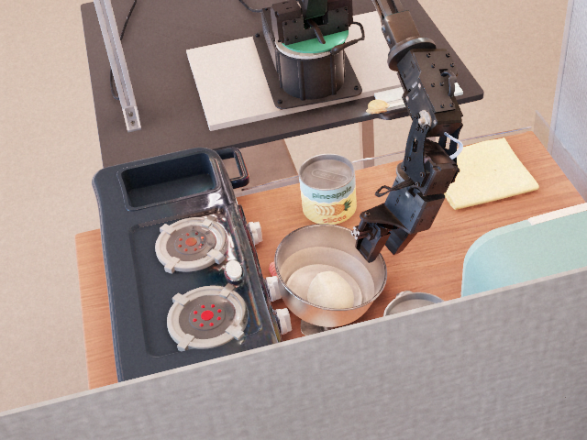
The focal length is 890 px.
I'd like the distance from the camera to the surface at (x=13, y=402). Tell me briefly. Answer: I'd say 1.79 m.
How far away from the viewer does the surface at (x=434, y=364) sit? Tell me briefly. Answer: Around 0.73 m.
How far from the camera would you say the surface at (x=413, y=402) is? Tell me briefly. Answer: It's roughly 0.75 m from the lens.
